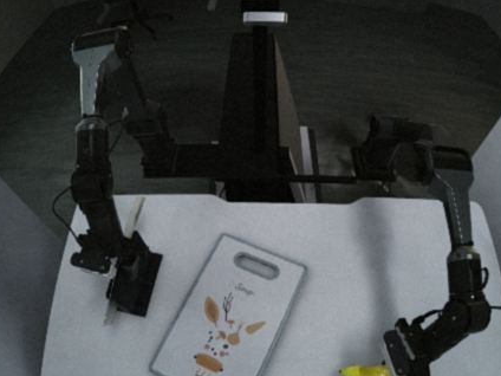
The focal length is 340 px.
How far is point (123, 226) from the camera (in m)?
0.84
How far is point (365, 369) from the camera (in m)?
0.58
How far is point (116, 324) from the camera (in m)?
0.71
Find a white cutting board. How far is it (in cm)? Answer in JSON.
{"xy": [222, 360], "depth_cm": 66.7}
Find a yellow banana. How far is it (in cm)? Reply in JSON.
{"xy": [350, 371], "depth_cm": 58.3}
